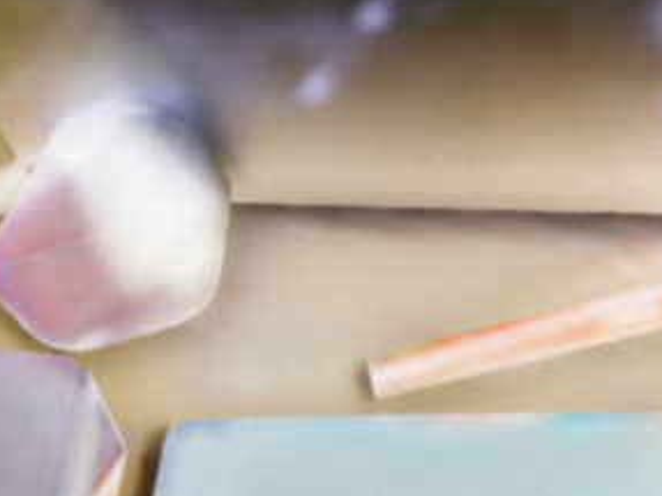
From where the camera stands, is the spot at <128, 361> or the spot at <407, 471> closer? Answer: spot at <407, 471>
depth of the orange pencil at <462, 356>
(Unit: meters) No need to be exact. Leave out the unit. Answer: 0.25
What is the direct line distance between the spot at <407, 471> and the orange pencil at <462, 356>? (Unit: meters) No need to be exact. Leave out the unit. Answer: 0.03
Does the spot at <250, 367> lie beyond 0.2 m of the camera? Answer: yes
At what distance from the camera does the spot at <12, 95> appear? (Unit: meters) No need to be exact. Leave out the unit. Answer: 0.25
